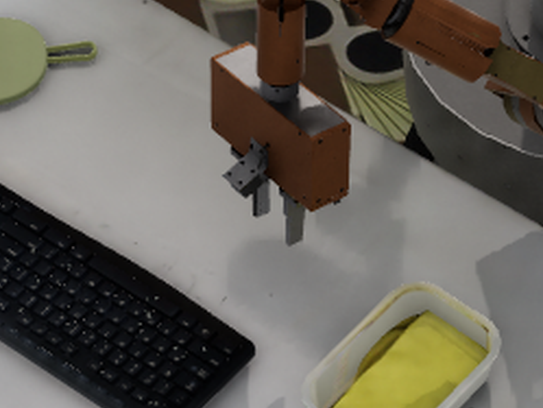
the off-white plastic tub at (317, 393) depth (from camera): 2.53 meters.
camera range to the point at (269, 245): 2.68 meters.
the black keyboard at (92, 350) distance from viewpoint: 2.59 meters.
relative depth the point at (14, 44) wrt the point at (454, 51): 0.41 meters.
distance between the point at (99, 195) and the black keyboard at (92, 350): 0.20 meters.
direct distance the point at (269, 245)–the off-white plastic tub at (317, 393): 0.21 meters.
